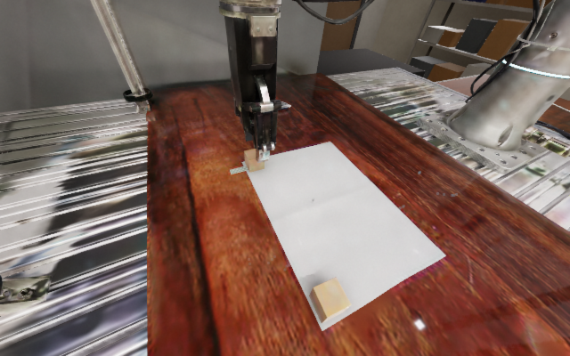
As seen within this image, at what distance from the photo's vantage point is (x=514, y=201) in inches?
14.65

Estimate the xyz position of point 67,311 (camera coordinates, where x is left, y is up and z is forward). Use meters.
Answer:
(0.230, -0.142, 0.215)

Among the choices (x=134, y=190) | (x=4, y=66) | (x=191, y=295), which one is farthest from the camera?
(x=4, y=66)

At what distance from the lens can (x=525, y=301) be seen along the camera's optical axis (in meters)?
0.252

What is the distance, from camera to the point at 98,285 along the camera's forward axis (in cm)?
23.5

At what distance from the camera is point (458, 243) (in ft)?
0.996

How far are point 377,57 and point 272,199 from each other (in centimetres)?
136.4

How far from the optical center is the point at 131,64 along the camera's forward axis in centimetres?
46.2

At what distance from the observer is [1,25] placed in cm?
40.8

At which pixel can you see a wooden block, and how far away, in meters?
[326,298], 0.212 meters

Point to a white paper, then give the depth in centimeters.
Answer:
(323,232), 30.1 centimeters

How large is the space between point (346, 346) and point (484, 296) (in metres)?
0.193

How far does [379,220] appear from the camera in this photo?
32.4cm

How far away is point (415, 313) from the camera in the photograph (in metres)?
0.235

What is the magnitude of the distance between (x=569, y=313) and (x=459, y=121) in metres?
0.409

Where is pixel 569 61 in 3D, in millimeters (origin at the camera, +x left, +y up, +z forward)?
(-500, 204, 357)

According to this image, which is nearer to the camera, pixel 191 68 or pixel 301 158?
pixel 301 158

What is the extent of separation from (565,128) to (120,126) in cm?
156.2

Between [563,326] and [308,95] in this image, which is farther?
[308,95]
